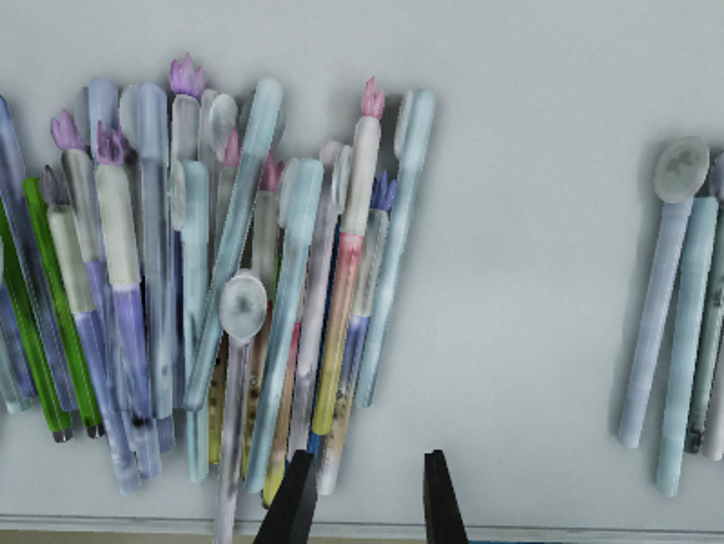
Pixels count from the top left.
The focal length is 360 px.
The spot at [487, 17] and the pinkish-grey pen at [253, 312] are 6.6in apart.
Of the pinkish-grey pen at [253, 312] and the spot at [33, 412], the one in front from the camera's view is the pinkish-grey pen at [253, 312].
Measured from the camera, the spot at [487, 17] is 6.5in away.
